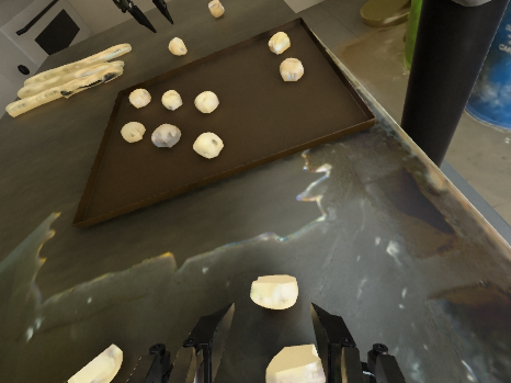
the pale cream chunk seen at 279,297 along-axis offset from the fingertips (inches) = 1.1
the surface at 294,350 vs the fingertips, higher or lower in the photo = lower
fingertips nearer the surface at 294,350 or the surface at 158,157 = surface at 294,350
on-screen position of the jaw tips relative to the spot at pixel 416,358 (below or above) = above
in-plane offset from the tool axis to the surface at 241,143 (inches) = left 2.0 and up 6.3
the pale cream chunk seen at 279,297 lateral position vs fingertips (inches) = right 0.2
